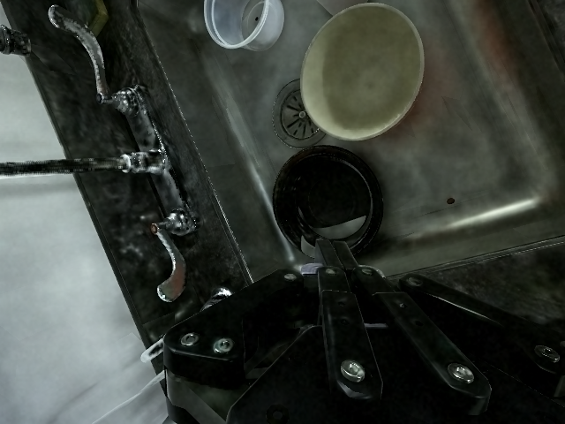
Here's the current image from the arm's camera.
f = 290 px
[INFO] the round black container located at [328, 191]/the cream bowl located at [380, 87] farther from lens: round black container
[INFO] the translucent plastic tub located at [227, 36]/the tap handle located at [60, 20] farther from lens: translucent plastic tub
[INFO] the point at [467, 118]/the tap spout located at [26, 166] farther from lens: point at [467, 118]
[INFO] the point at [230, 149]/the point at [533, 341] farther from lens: point at [230, 149]
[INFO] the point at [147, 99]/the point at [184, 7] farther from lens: point at [184, 7]
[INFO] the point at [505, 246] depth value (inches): 10.9
